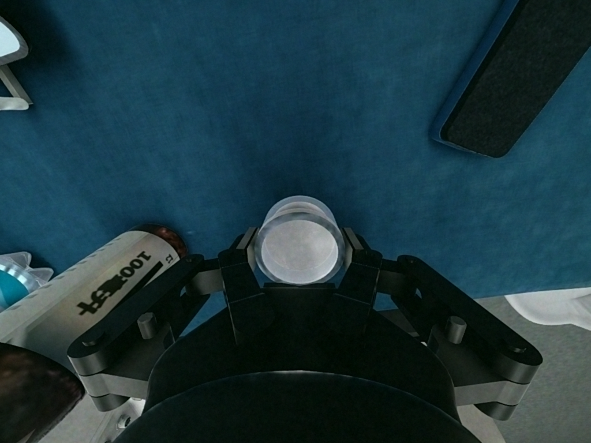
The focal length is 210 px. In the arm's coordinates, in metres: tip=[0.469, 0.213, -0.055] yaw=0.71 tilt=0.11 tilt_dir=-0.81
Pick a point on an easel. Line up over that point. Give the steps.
Easel: at (5, 104)
Spot straight below the gripper: (299, 229)
Gap right in the image: about -0.210 m
Gap up in the image: about 0.093 m
Image right, in the arm's axes = (cos(yaw), sin(yaw)) = (cos(0.71), sin(0.71)) = (0.758, 0.652)
Image up, in the arm's axes = (-sin(yaw), cos(yaw)) = (-0.652, 0.758)
Move = gap right * image right + gap up * image up = -0.210 * (0.758, 0.652) + 0.093 * (-0.652, 0.758) = (-0.220, -0.066) m
Target = tip + move = (0.469, 0.213) + (-0.220, -0.066) = (0.249, 0.147) m
Length of the move = sqrt((-0.220)^2 + (-0.066)^2) = 0.230 m
Already lined up (within 0.02 m)? 0.230 >= 0.02, so no
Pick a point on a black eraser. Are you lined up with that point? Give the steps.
Black eraser: at (522, 35)
Spot straight below the gripper: (299, 229)
Gap right in the image: about 0.133 m
Gap up in the image: about 0.126 m
Image right, in the arm's axes = (cos(yaw), sin(yaw)) = (cos(0.71), sin(0.71)) = (0.758, 0.652)
Image up, in the arm's axes = (-sin(yaw), cos(yaw)) = (-0.652, 0.758)
Move = gap right * image right + gap up * image up = 0.133 * (0.758, 0.652) + 0.126 * (-0.652, 0.758) = (0.019, 0.182) m
Target = tip + move = (0.469, 0.213) + (0.019, 0.182) = (0.488, 0.395) m
Length of the move = sqrt(0.019^2 + 0.182^2) = 0.183 m
Lined up (within 0.02 m)? 0.183 >= 0.02, so no
